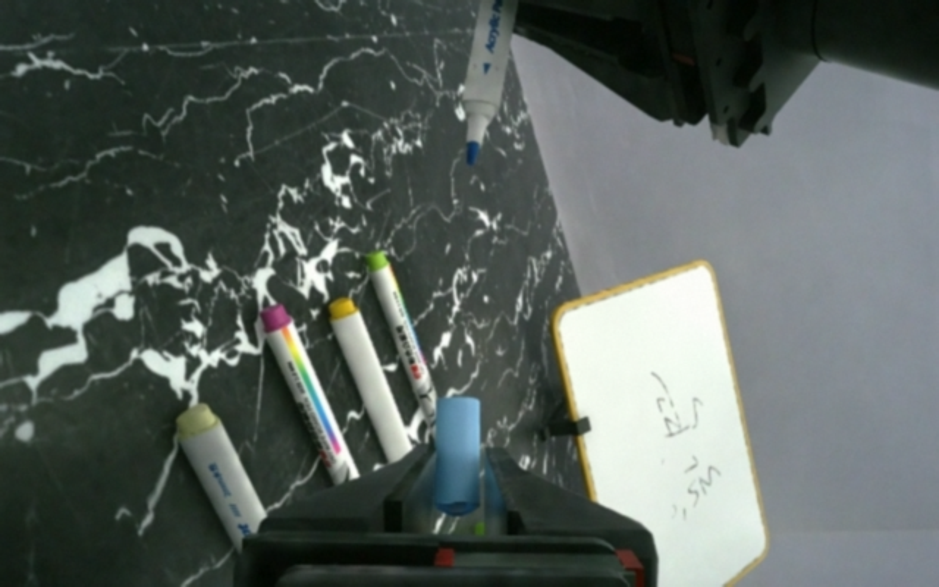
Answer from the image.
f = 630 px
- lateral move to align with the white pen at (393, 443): 1.2 in to the left
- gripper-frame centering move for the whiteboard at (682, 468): 7.6 in to the right, then 3.0 in down
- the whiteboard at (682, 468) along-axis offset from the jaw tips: 15.2 in
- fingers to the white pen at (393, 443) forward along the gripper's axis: 4.3 in
